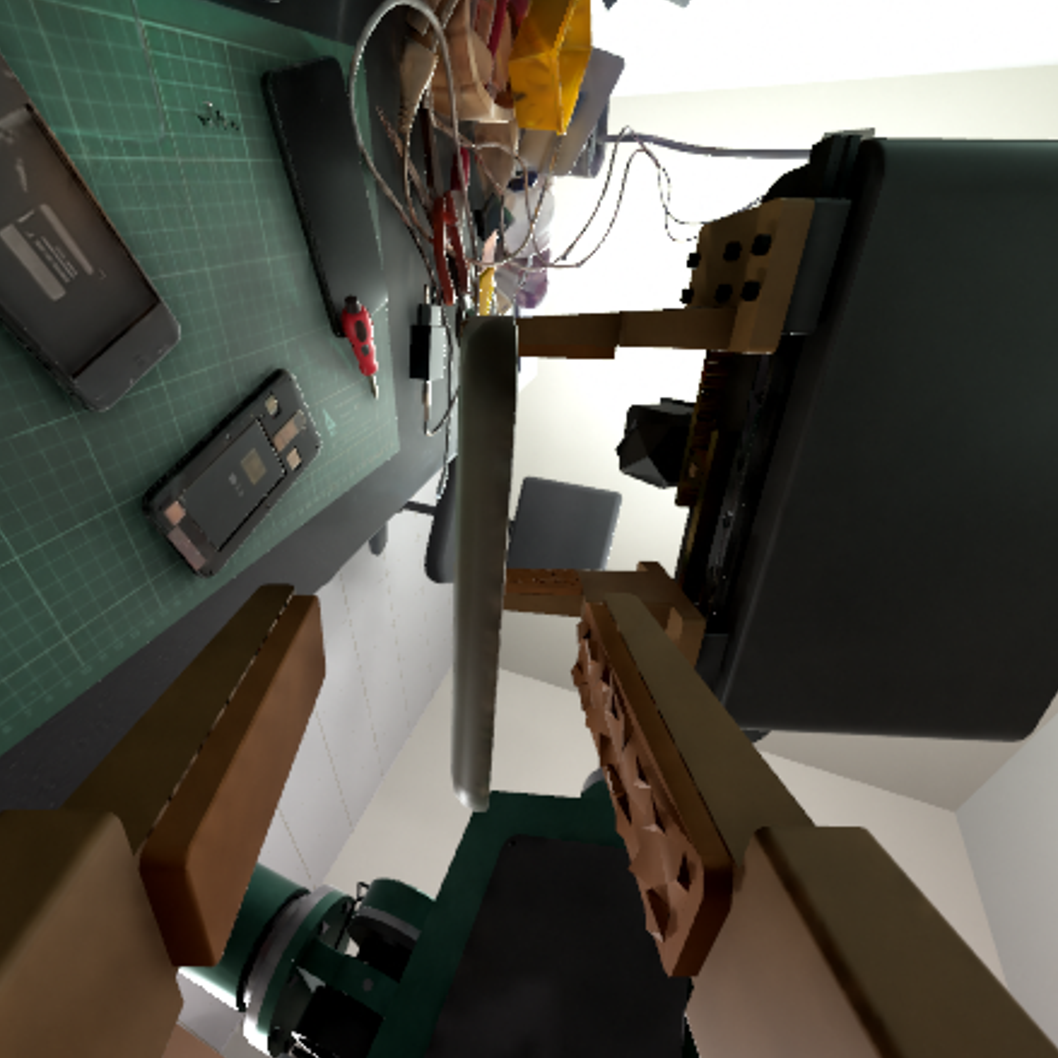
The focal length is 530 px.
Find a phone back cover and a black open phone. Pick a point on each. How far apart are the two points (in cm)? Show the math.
Phone back cover: at (485, 418), depth ~ 5.6 cm
Black open phone: at (191, 543), depth ~ 31.6 cm
Offset across the image ~ 16.6 cm
Depth offset = 31.6 - 5.6 = 26.0 cm
Total distance = sqrt(offset across the image**2 + depth offset**2) = sqrt(16.6**2 + 26.0**2) = 30.8 cm
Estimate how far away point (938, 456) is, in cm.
11.3
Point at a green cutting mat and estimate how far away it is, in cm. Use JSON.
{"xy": [22, 502], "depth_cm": 23.7}
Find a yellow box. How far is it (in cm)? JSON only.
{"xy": [548, 34], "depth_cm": 44.6}
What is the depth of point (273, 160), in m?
0.32
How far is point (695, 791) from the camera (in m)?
0.04
